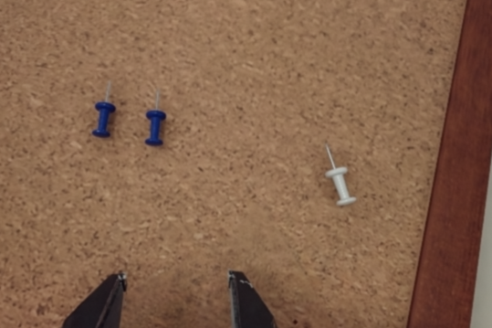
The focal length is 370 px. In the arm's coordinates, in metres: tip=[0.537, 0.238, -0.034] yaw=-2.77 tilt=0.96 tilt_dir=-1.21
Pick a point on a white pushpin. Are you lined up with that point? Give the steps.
White pushpin: at (342, 187)
Where the gripper would land, going straight down: (182, 279)
Error right in the image ≈ 0.056 m
Error up in the image ≈ 0.031 m
Image right, in the arm's axes = (cos(yaw), sin(yaw)) = (cos(-2.77), sin(-2.77)) = (-0.932, -0.363)
Image up, in the arm's axes = (-sin(yaw), cos(yaw)) = (0.363, -0.932)
Move = error right × image right + error up × image up = 0.056 × (-0.932, -0.363) + 0.031 × (0.363, -0.932) = (-0.041, -0.049) m
New position = tip + move = (0.537, 0.238) + (-0.041, -0.049) = (0.496, 0.189) m
Distance to move = √((-0.041)² + (-0.049)²) = 0.064 m
Lined up (within 0.02 m)? 0.064 ≥ 0.02, so no
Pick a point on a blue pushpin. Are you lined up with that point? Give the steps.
Blue pushpin: at (158, 117)
Where the gripper would land, going straight down: (182, 279)
Error right in the image ≈ -0.011 m
Error up in the image ≈ 0.058 m
Image right, in the arm's axes = (cos(yaw), sin(yaw)) = (cos(-2.77), sin(-2.77)) = (-0.932, -0.363)
Image up, in the arm's axes = (-sin(yaw), cos(yaw)) = (0.363, -0.932)
Move = error right × image right + error up × image up = -0.011 × (-0.932, -0.363) + 0.058 × (0.363, -0.932) = (0.031, -0.050) m
New position = tip + move = (0.537, 0.238) + (0.031, -0.050) = (0.568, 0.188) m
Distance to move = √(0.031² + (-0.050)²) = 0.059 m
Lined up (within 0.02 m)? 0.059 ≥ 0.02, so no
